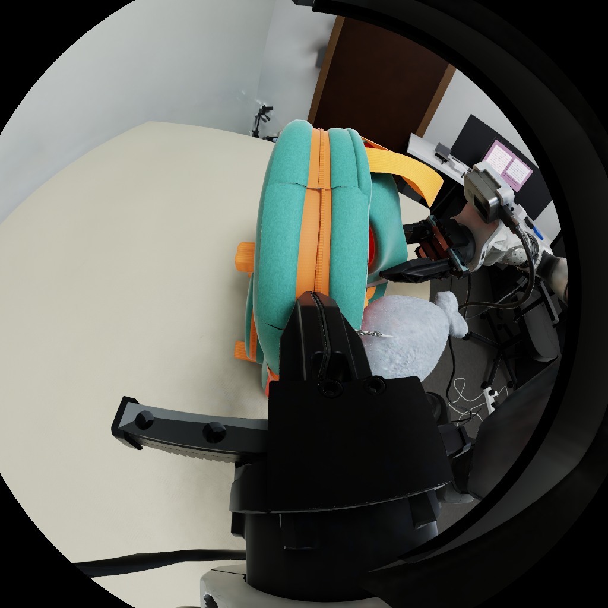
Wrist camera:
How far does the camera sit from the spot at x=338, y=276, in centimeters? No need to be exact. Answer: 12 cm.
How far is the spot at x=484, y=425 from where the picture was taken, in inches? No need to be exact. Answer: 10 in.
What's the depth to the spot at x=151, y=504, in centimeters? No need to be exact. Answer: 16 cm.
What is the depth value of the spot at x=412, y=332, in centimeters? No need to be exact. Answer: 16 cm.
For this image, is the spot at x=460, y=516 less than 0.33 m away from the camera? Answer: No.
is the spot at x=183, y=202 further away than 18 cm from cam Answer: Yes.
